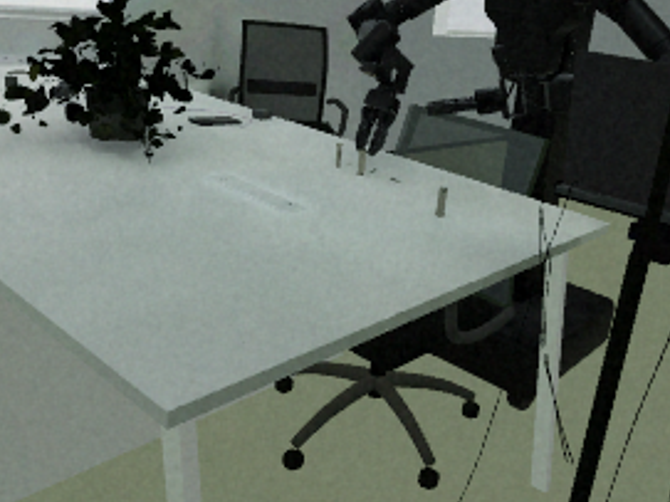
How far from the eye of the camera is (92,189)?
1.547 m

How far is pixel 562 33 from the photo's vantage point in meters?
1.867

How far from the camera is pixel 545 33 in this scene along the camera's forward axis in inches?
72.07

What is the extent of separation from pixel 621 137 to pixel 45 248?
3.205 feet

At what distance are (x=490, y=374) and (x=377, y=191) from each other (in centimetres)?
75.5

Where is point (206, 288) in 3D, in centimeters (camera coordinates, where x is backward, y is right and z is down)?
(-113.8, -19.9, 5.8)

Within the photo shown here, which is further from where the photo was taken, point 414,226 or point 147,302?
point 414,226

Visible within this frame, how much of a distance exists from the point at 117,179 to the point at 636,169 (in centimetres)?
110.4

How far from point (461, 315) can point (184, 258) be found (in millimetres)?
844

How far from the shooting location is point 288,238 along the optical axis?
1.363 m

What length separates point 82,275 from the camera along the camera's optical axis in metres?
1.151

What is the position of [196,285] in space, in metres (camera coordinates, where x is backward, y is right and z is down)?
(-1.144, -0.215, 0.054)

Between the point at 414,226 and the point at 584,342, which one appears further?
the point at 584,342

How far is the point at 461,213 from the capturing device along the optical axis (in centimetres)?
159.1

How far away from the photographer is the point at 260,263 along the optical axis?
1244mm

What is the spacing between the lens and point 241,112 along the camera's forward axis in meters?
2.432

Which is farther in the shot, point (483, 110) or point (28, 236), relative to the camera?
point (483, 110)
